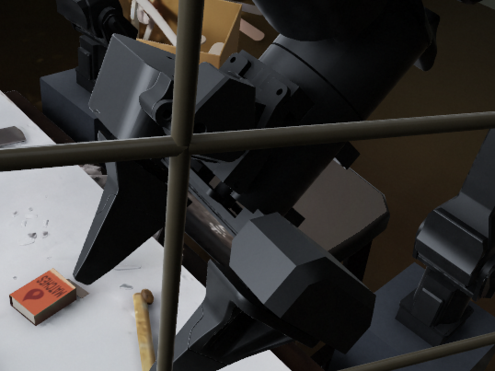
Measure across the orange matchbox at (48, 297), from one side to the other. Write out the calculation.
True size ≈ 4.2 cm
Edges: (36, 278), (57, 312)
Apparent size = √((57 − 36)² + (312 − 278)²) = 40 px
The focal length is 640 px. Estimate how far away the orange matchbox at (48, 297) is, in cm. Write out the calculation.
Depth = focal length × true size / apparent size = 640 × 4.2 / 40 = 67.2 cm
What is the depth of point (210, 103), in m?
0.23
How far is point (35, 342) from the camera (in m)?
0.63
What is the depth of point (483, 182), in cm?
58.7
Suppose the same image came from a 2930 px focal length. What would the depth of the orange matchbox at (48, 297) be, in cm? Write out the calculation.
Depth = focal length × true size / apparent size = 2930 × 4.2 / 40 = 307.6 cm
